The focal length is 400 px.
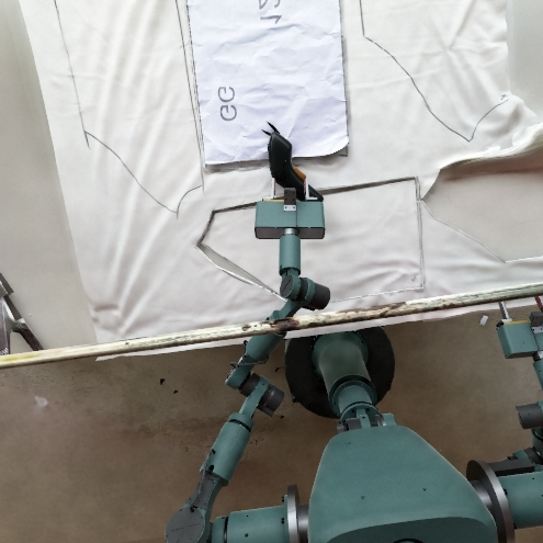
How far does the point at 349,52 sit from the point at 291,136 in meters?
0.243

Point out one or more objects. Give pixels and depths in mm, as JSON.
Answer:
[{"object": "metal spring clamp", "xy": [6, 318], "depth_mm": 1090}, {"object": "rusty white bar", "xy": [325, 321], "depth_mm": 737}]

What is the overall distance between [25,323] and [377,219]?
0.995 metres

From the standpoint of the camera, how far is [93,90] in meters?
1.034

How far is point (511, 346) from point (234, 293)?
2.302 feet

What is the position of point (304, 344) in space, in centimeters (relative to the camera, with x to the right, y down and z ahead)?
(14.0, 31.2, 167.3)

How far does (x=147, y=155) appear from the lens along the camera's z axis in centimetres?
104.7

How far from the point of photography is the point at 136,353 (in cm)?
113.1

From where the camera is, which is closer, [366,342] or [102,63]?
[102,63]

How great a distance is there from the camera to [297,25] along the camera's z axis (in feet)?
3.208

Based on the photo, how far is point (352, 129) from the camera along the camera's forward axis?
39.86 inches

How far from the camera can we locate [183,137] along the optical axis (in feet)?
3.405

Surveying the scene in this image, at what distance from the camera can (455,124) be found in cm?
99.8

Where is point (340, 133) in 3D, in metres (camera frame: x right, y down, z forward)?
(0.174, -0.345, 1.004)

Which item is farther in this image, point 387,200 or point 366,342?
point 366,342

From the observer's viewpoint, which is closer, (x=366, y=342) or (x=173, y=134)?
(x=173, y=134)

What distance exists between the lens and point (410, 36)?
38.47 inches

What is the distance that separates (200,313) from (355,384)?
0.537 meters
